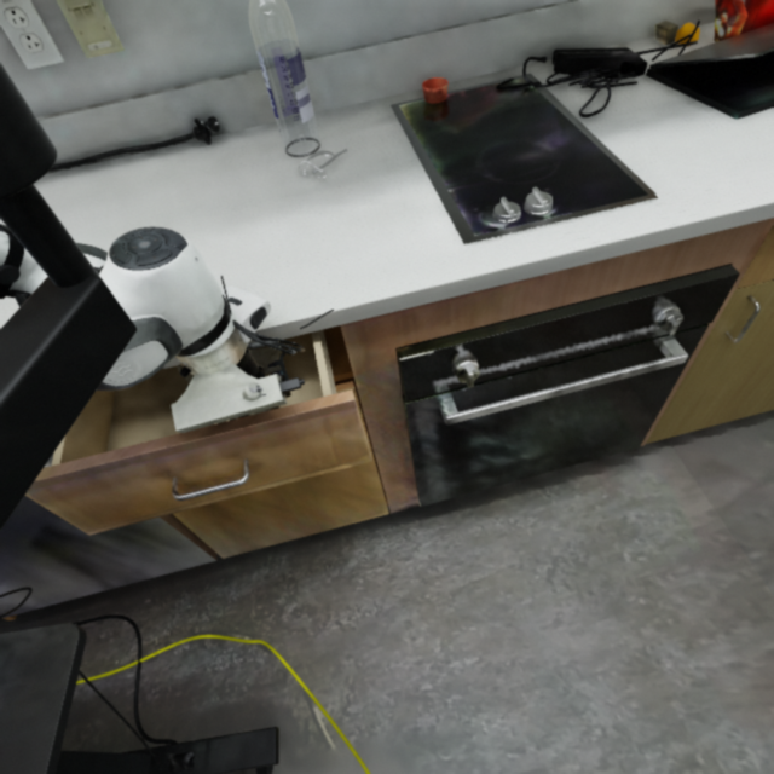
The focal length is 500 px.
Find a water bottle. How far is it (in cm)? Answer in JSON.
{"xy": [287, 64], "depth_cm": 85.7}
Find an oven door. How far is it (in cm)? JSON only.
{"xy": [487, 413], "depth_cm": 93.2}
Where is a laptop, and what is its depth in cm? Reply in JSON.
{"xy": [737, 92], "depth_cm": 92.4}
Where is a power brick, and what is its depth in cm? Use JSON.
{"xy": [582, 65], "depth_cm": 104.8}
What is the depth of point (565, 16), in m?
1.06
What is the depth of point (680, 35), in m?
1.07
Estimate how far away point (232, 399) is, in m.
0.60
